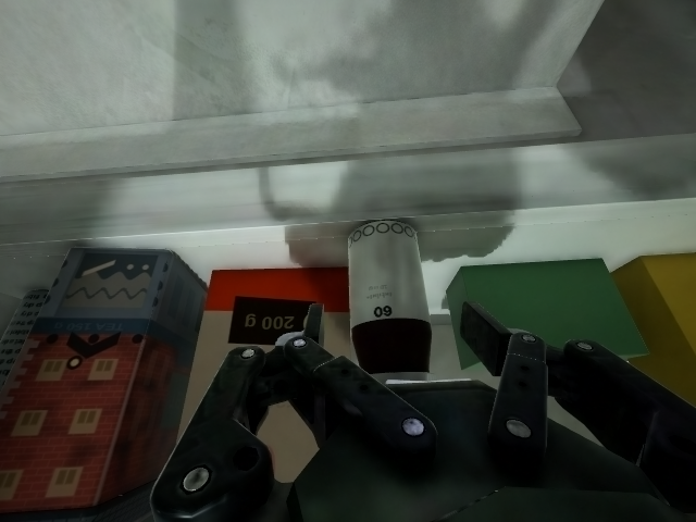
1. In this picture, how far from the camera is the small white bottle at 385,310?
15.7 cm.
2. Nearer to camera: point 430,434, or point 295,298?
Point 430,434.
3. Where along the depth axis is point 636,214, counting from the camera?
19.0 cm.
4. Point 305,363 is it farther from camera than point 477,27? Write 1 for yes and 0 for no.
0
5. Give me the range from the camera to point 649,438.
7.3 cm.
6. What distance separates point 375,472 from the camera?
6.5 cm.
